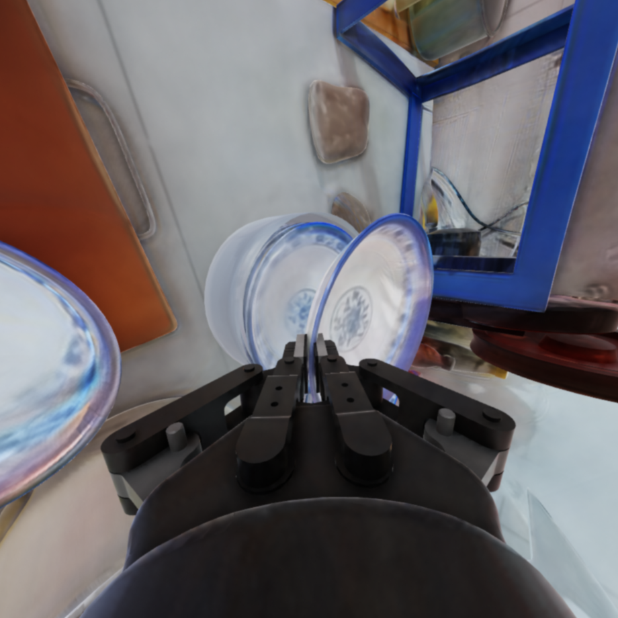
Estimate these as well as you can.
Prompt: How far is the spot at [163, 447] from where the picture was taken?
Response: Estimated at 75 millimeters.

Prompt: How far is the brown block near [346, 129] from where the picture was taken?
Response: Estimated at 359 millimeters.

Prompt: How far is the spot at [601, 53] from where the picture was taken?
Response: Estimated at 183 millimeters.

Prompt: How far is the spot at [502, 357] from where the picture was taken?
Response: Estimated at 244 millimeters.

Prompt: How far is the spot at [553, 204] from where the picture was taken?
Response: Estimated at 210 millimeters.

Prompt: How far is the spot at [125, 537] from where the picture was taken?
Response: Estimated at 119 millimeters.

